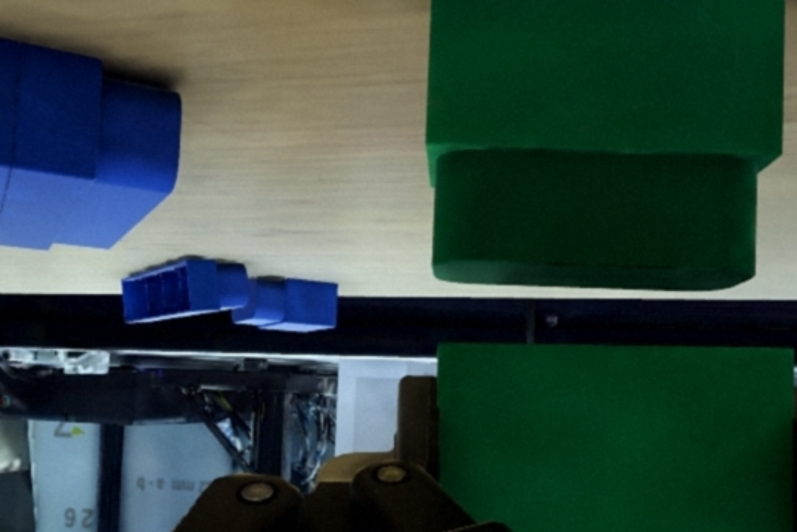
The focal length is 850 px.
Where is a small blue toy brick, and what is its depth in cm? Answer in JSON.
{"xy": [318, 311], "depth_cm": 59.9}
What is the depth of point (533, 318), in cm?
76.2
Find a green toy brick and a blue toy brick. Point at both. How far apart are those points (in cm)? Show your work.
Green toy brick: at (638, 166), depth ≈ 15.2 cm
Blue toy brick: at (55, 192), depth ≈ 22.8 cm
Offset across the image ≈ 13.7 cm
Depth offset = 22.8 - 15.2 = 7.6 cm
Total distance = √(offset across the image² + depth offset²) = √(13.7² + 7.6²) = 15.7 cm
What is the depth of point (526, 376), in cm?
15.0
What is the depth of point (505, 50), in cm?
15.2
